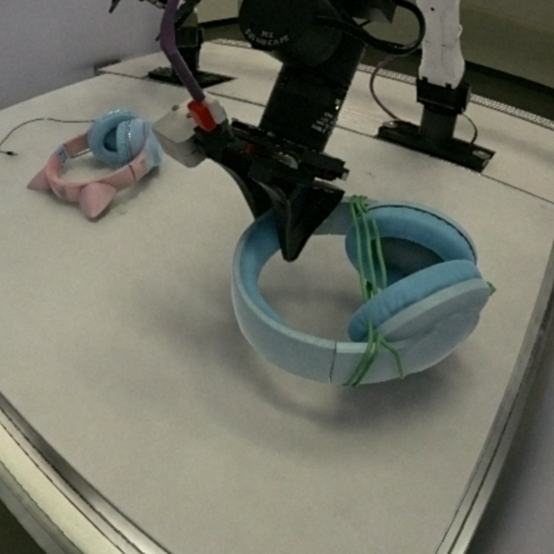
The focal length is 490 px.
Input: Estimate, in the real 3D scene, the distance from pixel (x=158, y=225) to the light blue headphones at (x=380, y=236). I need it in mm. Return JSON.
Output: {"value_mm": 285}
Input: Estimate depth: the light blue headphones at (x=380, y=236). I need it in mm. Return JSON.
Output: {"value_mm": 397}
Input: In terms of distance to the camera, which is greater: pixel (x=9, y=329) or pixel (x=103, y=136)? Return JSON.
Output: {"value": "pixel (x=103, y=136)"}
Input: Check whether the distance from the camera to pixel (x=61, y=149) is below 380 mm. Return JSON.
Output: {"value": false}
